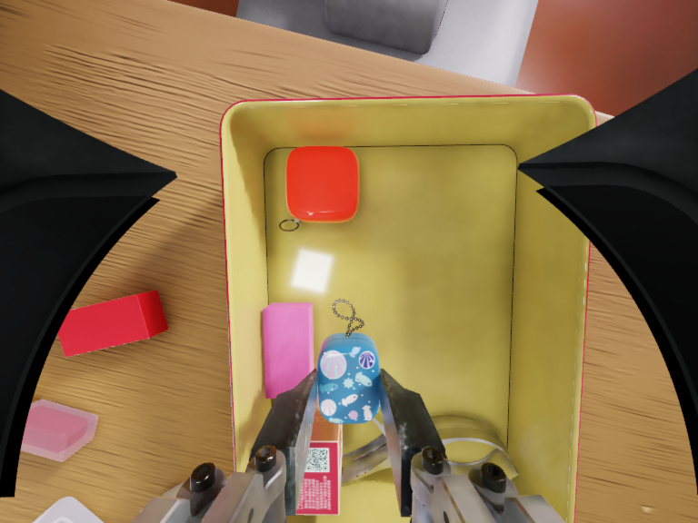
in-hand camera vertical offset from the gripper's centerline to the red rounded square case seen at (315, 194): Up 10cm
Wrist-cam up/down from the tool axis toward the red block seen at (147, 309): Up
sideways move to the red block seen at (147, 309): Left 13cm
